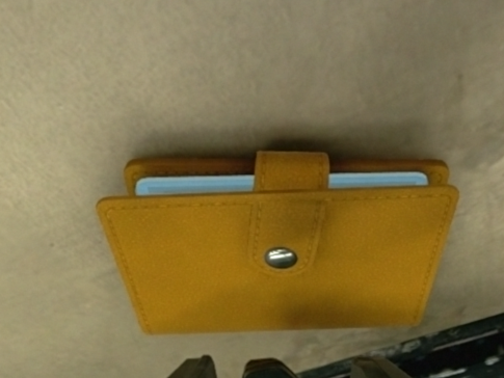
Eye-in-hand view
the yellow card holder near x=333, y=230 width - 10.4 cm
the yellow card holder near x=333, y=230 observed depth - 17.2 cm
